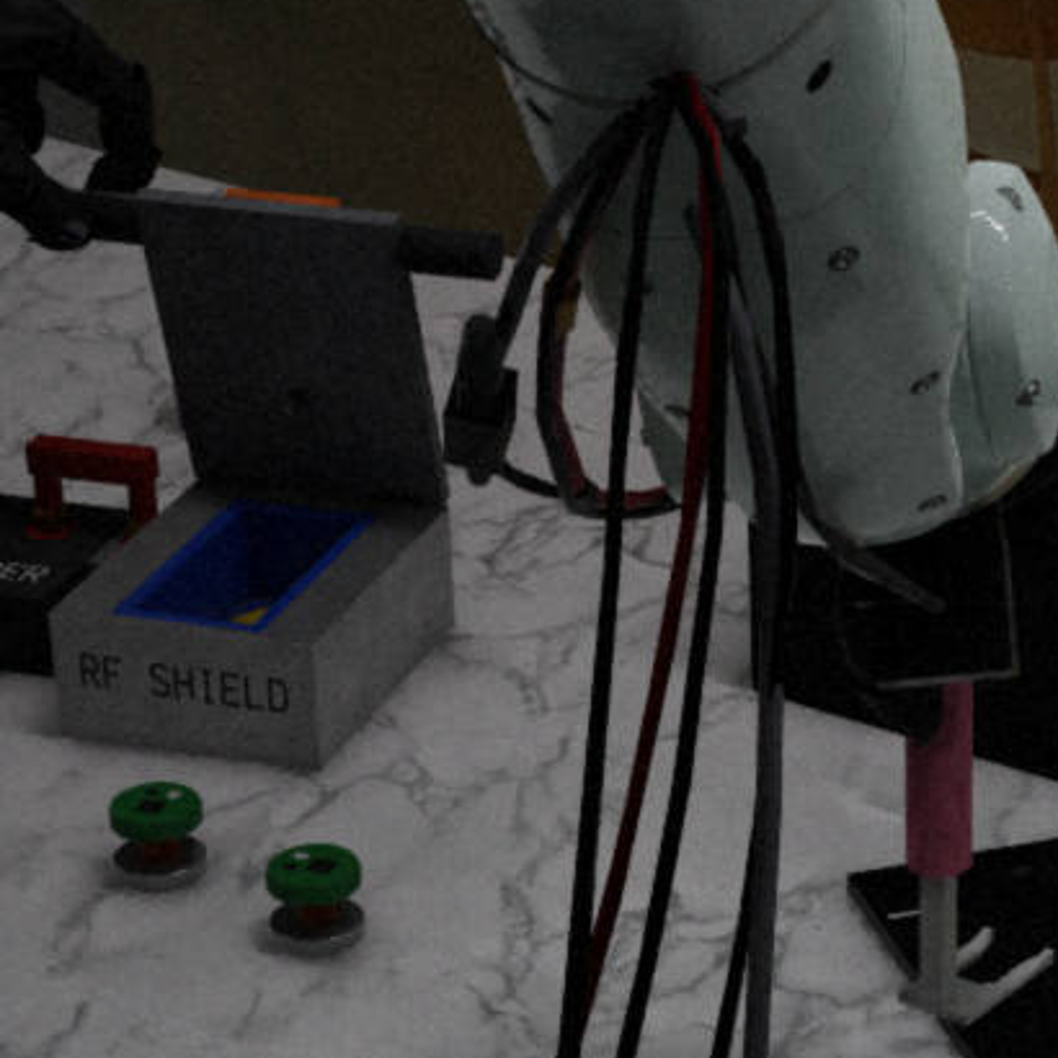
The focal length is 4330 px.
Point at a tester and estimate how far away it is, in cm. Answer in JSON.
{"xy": [339, 445], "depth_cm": 165.3}
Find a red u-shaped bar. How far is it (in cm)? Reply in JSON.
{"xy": [63, 458], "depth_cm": 166.5}
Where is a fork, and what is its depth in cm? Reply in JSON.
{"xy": [950, 778], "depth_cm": 127.6}
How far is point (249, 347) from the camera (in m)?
1.63
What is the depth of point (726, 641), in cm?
167.7
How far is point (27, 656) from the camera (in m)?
1.64
